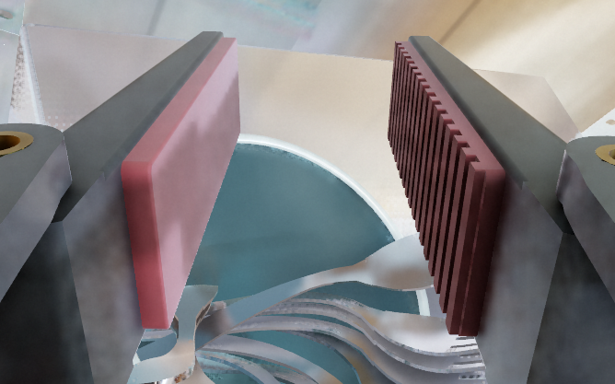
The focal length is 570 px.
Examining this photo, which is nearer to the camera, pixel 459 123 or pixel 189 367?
pixel 459 123

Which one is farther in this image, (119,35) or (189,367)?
(119,35)

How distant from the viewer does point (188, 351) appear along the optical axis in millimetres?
183

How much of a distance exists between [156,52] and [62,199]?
188 mm

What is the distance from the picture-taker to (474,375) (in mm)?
185

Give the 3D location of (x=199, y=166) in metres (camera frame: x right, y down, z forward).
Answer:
(-0.016, -0.004, 0.083)

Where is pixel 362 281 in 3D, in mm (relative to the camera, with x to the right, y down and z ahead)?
(21, 34, 216)

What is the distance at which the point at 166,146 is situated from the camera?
6.4 centimetres

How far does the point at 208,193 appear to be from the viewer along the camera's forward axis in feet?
0.298

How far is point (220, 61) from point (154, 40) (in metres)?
0.139

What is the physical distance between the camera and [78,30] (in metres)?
0.211

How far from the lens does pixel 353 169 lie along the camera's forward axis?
0.240 metres

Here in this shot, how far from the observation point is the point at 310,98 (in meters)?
0.252

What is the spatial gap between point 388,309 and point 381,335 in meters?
0.028

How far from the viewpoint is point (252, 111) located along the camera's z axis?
0.757 ft

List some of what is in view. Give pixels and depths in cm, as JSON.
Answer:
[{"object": "fork", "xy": [423, 342], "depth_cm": 19.6}]

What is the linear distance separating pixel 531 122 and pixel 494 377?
0.031m

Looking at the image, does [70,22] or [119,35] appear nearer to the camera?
[119,35]
